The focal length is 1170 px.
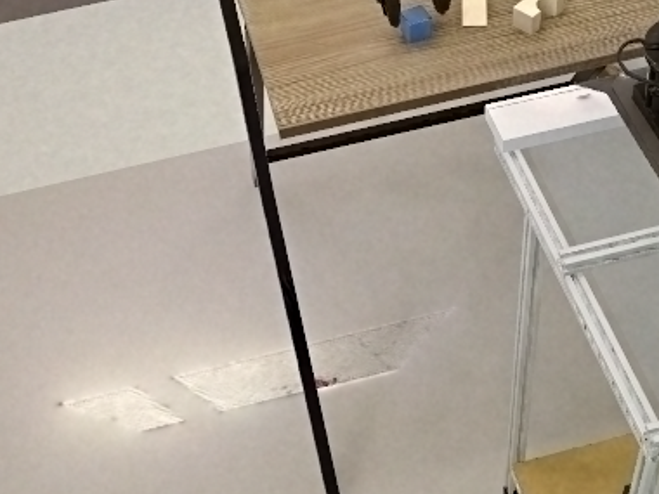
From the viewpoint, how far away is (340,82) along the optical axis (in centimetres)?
136.3

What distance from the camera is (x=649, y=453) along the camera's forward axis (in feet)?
3.467

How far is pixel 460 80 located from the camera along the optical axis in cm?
134.9

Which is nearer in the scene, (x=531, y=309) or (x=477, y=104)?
(x=531, y=309)

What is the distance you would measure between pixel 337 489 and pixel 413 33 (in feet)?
2.451

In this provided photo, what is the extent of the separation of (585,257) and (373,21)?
435 mm

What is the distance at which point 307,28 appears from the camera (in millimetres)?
1430

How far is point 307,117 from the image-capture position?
1.329m

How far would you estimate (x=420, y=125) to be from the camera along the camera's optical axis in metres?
2.172

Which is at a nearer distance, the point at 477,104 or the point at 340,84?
the point at 340,84

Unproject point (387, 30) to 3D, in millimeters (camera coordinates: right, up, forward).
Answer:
(71, 264, 1417)

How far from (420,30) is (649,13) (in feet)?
0.910

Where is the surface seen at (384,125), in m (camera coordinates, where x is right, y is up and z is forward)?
(0.102, 0.226, 2.165)

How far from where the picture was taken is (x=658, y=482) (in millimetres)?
1097

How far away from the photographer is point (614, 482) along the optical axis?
5.292 feet

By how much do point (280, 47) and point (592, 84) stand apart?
0.373 meters

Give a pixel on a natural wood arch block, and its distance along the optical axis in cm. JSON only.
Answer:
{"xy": [531, 14], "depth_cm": 137.0}
